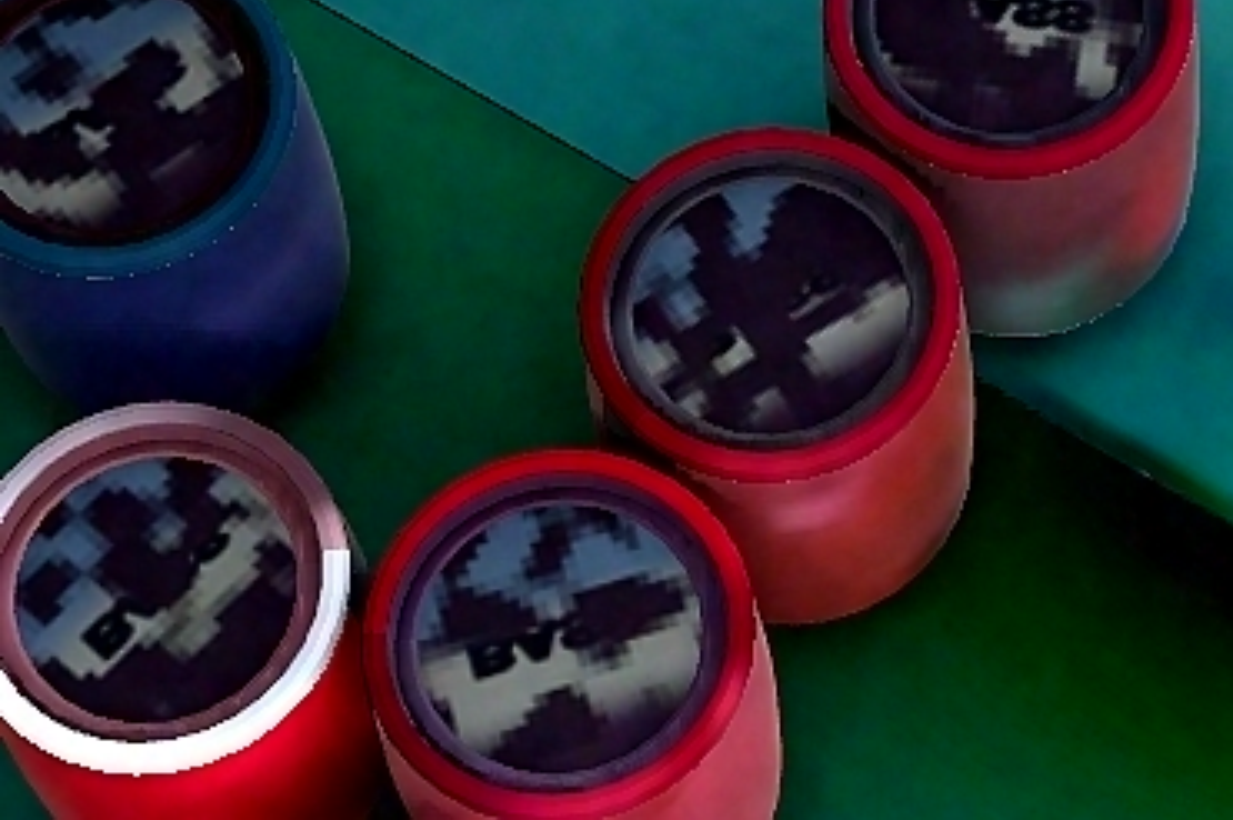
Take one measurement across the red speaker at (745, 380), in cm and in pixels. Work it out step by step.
Real size: about 7.4 cm
Opposite edges: (590, 401), (969, 351)
Size in pixels = sqrt((969 - 590)^2 + (401 - 351)^2) = 382 px
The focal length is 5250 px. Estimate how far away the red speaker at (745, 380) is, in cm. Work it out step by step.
Distance from the camera = focal length * real size / size in pixels = 5250 * 7.4 / 382 = 101.7 cm
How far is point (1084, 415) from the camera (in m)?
1.102
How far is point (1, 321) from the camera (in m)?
1.077
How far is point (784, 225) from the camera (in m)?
1.032
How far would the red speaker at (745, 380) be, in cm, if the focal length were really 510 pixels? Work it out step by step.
Distance from the camera = focal length * real size / size in pixels = 510 * 7.4 / 382 = 9.9 cm
